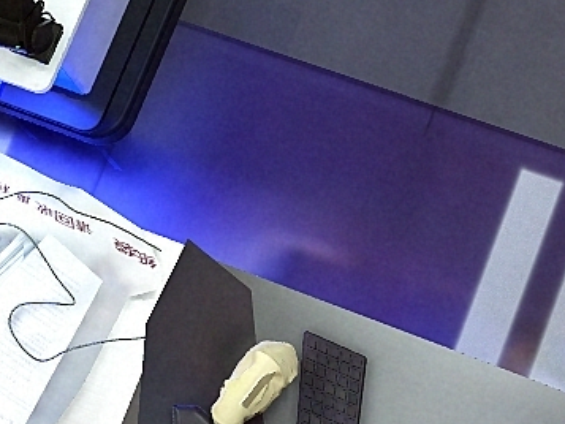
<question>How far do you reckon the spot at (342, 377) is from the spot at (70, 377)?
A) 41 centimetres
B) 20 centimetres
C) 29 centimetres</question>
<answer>A</answer>
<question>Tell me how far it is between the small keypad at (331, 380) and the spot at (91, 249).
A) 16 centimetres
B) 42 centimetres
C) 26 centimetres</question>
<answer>B</answer>
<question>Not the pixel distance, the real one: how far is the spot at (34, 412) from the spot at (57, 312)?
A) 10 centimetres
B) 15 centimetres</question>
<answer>B</answer>
